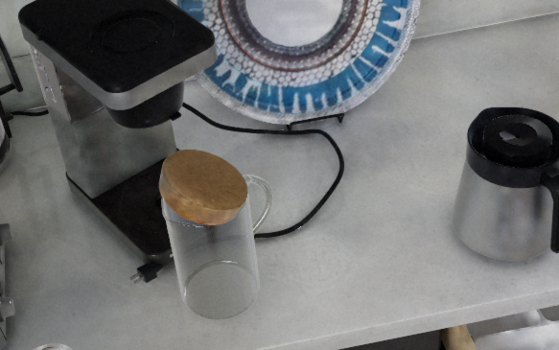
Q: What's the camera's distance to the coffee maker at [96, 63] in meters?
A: Approximately 1.17 meters.
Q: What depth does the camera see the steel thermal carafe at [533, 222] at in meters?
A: About 1.28 meters.
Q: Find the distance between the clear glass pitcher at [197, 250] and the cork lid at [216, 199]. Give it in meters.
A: That's roughly 0.08 meters.
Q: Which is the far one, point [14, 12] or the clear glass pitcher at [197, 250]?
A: My answer is point [14, 12].
